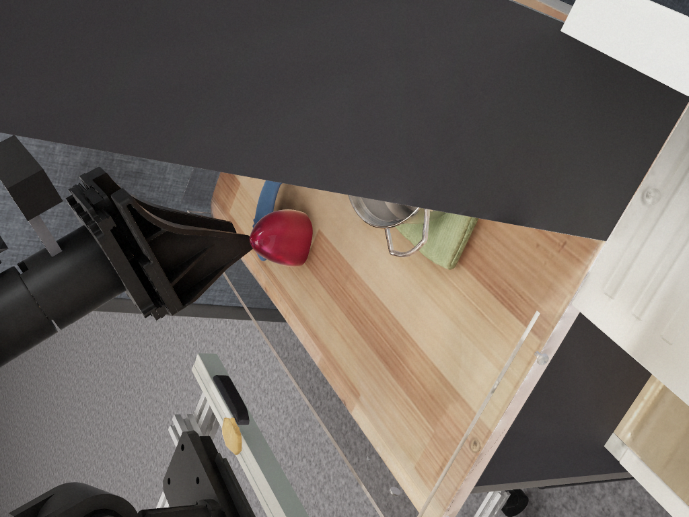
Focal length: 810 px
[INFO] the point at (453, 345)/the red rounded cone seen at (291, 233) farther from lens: The red rounded cone seen at (291, 233).
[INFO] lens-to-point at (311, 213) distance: 62.1 cm.
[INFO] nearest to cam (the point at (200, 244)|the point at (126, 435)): The point at (200, 244).
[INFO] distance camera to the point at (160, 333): 228.0 cm.
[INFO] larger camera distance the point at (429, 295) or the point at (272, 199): The point at (272, 199).
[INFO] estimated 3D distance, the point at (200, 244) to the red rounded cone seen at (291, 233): 7.0 cm.
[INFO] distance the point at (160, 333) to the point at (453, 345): 189.6 cm.
